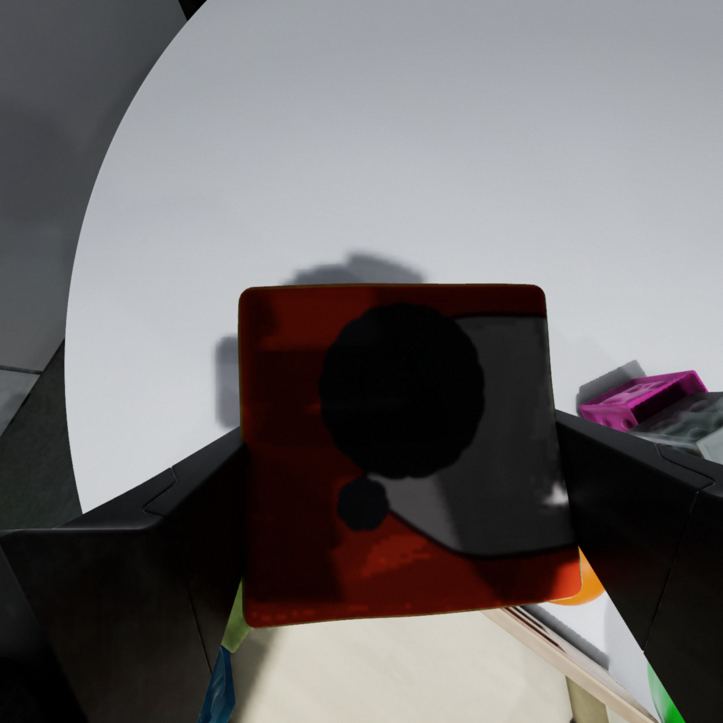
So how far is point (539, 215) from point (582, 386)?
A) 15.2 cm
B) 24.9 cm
A)
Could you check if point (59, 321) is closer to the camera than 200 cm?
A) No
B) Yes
B)
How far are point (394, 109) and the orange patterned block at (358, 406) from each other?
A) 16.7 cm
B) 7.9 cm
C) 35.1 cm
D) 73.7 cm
C)
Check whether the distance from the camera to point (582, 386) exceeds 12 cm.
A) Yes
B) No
A)
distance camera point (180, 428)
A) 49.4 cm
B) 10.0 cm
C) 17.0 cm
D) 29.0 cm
D)
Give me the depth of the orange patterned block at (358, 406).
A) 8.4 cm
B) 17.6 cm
A)
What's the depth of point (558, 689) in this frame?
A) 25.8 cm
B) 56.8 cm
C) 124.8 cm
A)
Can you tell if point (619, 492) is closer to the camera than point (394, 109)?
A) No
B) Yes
B)
